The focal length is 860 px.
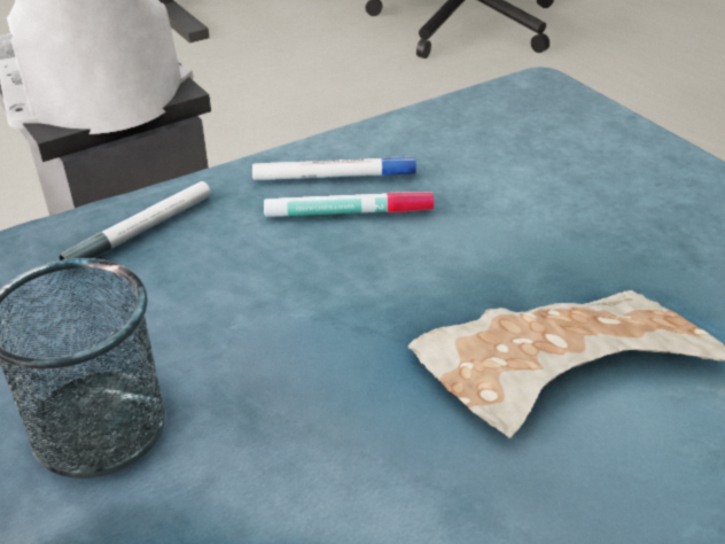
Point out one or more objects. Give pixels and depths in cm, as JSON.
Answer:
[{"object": "blue capped marker", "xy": [330, 165], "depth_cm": 74.5}, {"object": "red capped marker", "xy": [330, 204], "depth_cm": 70.1}, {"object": "black mesh pen holder", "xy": [98, 417], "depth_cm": 53.5}, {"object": "black capped marker", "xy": [203, 189], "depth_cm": 71.9}]

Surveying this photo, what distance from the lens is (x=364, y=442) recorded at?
523 mm

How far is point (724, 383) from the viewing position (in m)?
0.559

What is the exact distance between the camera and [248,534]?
47.3 centimetres

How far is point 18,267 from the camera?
2.158 ft

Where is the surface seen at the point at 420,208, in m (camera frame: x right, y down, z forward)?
(0.048, -0.053, 0.706)

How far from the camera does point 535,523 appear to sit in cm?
47.7

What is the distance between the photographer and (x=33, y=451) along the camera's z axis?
510mm

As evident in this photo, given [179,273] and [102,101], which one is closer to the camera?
[179,273]

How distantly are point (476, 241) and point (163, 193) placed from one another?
0.892ft

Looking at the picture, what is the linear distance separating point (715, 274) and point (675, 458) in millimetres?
191

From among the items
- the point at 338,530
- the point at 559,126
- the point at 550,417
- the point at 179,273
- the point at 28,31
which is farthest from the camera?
the point at 559,126

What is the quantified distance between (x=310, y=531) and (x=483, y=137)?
1.492 ft

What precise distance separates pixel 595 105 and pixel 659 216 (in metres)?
0.194

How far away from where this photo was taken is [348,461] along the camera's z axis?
51.1 cm

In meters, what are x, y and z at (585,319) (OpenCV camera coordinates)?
(0.150, 0.032, 0.574)

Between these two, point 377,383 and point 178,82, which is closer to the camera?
point 377,383

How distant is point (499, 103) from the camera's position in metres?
0.861
